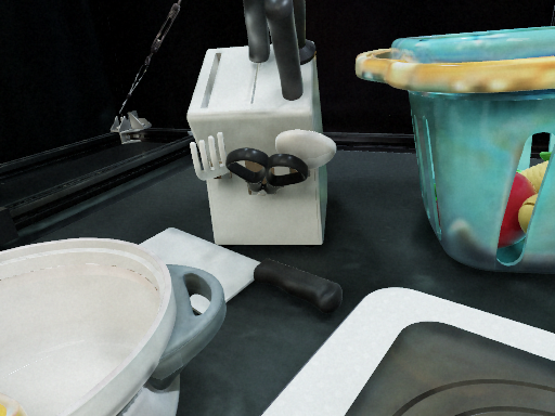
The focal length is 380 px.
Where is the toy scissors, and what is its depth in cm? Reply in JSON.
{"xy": [266, 172], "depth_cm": 20.7}
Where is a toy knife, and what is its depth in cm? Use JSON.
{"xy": [293, 73], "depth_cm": 19.7}
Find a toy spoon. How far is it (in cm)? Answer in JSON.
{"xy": [298, 143], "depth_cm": 19.0}
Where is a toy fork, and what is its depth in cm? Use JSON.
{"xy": [219, 168], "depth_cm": 21.5}
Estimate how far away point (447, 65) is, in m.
0.157
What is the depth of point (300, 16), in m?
0.207
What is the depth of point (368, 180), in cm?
38.8
